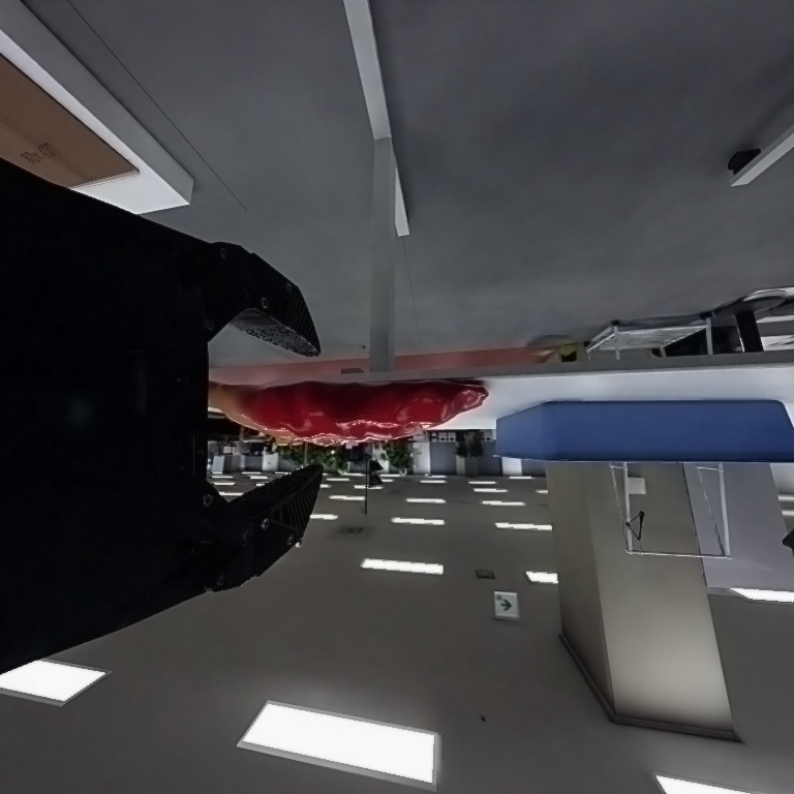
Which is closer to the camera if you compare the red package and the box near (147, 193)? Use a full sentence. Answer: Comparing the red package and the box near (147, 193), the smaller distance from the camera belongs to the red package.
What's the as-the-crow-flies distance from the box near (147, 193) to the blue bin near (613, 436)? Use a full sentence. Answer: The Euclidean distance from the box near (147, 193) to the blue bin near (613, 436) measures 50.4 in.
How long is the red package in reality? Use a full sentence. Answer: End to end, the red package spans about 7.7 in.
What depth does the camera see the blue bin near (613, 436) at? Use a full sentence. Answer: The blue bin near (613, 436) lies at roughly 11.8 in from the camera.
